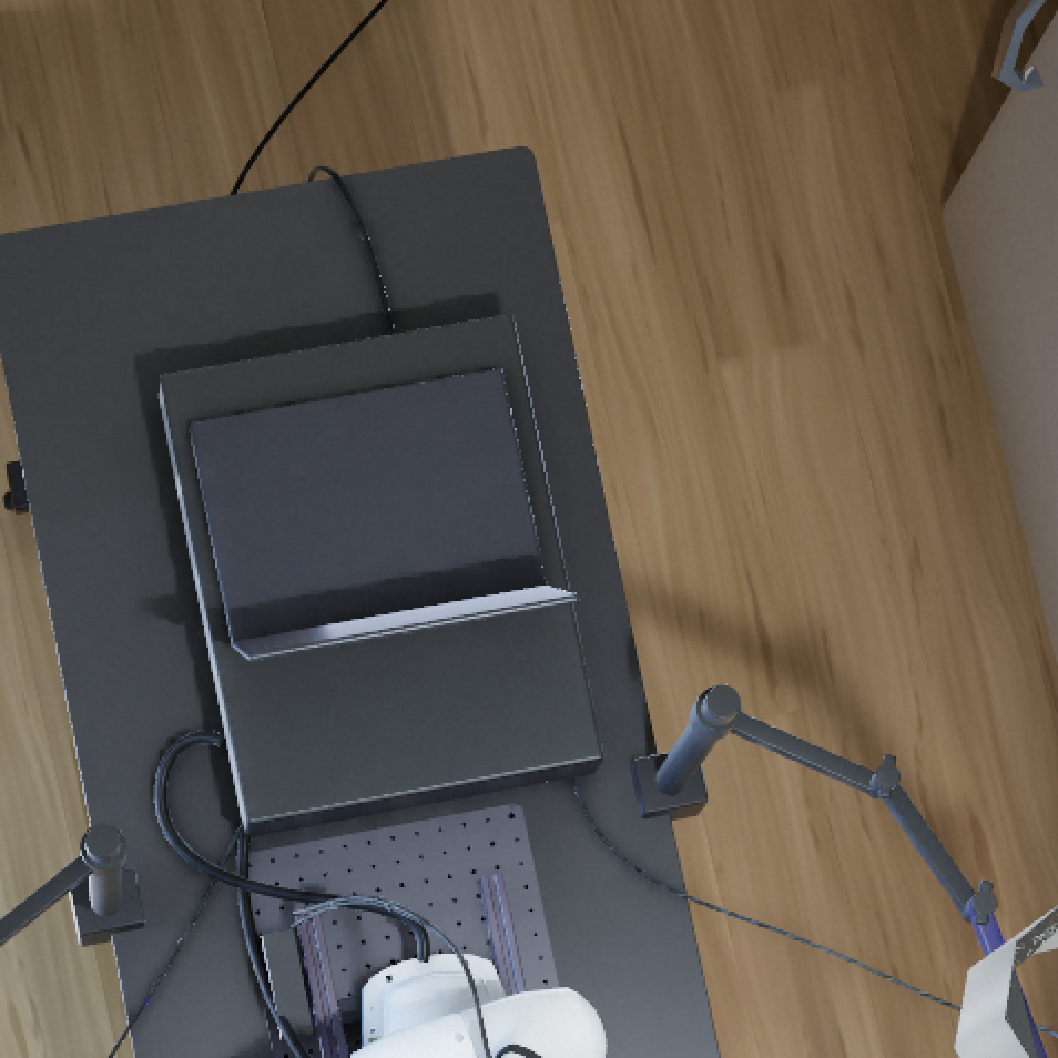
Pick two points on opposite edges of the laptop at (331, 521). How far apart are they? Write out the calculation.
Actual size ≈ 32.7 cm
Opposite edges: (213, 543), (525, 487)
Size in the image = √((525 - 213)² + (543 - 487)²) = 317 px
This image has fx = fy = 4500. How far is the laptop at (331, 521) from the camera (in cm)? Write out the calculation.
Depth = focal length × actual size / size in the image = 4500 × 32.7 / 317 = 464.2 cm
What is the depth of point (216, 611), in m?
4.63
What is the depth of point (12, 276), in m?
4.75
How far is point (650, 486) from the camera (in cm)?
557.3
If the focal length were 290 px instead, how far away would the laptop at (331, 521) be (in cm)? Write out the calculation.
Depth = focal length × actual size / size in the image = 290 × 32.7 / 317 = 29.9 cm
